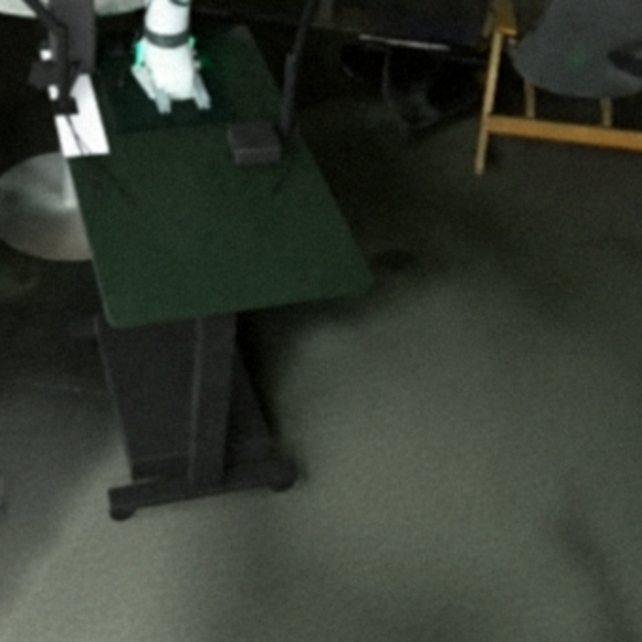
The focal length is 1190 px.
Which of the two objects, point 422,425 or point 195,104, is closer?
point 195,104

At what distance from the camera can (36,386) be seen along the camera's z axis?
3682mm

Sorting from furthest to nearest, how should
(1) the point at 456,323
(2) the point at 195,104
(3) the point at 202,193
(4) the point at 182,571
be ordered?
(1) the point at 456,323 → (4) the point at 182,571 → (2) the point at 195,104 → (3) the point at 202,193

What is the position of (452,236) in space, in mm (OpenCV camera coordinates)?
(481, -310, 4406)

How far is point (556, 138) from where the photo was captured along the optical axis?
15.247ft

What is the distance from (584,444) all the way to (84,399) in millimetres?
1556

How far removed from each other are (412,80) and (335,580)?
87.90 inches

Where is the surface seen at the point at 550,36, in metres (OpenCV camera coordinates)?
(0.817, -1.015, 4.259)

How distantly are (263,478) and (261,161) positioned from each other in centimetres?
96.2

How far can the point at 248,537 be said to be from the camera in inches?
133.24

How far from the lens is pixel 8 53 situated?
4961 mm

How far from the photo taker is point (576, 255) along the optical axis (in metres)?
4.404

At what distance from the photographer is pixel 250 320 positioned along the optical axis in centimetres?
399.0

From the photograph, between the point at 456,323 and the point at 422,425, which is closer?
the point at 422,425

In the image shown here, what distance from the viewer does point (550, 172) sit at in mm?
4747

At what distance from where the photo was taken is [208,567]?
3300 mm

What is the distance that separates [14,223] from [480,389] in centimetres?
173.5
